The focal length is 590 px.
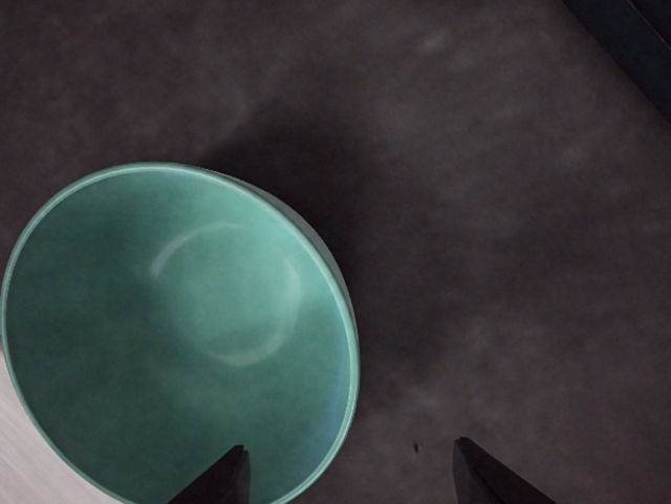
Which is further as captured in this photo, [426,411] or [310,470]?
[426,411]

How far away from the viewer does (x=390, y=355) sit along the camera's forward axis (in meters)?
0.235

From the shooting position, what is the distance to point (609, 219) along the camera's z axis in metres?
0.207

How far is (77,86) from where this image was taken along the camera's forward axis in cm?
23.2

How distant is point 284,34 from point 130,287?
11.4 cm

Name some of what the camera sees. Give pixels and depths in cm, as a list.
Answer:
- teal bowl (160, 375): 24.0 cm

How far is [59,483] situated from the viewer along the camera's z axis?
28.5cm

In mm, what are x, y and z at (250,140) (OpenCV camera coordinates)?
(-32, -42, 224)

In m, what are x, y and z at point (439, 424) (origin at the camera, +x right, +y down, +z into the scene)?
(0.042, 0.070, 0.238)

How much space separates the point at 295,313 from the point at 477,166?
8.8cm

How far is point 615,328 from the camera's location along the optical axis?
21.6 centimetres

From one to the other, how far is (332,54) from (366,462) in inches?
6.46

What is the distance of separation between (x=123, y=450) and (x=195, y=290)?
0.065 m

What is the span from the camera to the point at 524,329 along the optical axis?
222 millimetres

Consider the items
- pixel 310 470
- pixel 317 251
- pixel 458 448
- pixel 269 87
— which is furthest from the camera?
pixel 269 87

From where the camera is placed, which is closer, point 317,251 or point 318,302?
point 317,251

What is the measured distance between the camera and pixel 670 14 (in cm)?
18.3

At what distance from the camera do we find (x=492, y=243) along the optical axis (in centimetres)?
21.6
